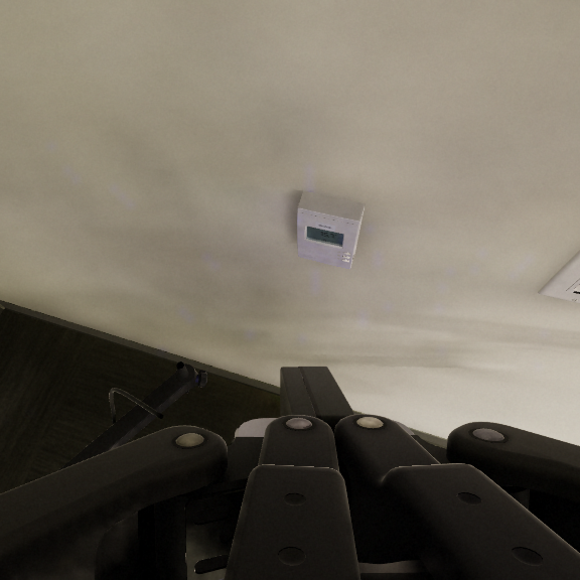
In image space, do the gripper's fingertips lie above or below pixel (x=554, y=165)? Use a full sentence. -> In the shot, the gripper's fingertips are below pixel (x=554, y=165).
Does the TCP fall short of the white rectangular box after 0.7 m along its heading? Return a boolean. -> false
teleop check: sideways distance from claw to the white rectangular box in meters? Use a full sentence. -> I need to move sideways to line up with the white rectangular box, and the move is 0.069 m right.
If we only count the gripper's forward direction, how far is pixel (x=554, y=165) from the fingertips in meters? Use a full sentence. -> In the pointing direction, the distance still to close between the jaws and pixel (x=554, y=165) is 0.283 m.
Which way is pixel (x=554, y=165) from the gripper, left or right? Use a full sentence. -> Aligning the TCP with pixel (x=554, y=165) requires a shift to the right.
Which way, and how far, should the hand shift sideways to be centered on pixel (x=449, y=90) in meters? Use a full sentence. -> The left-right offset of pixel (x=449, y=90) with respect to the end effector is 0.144 m right.
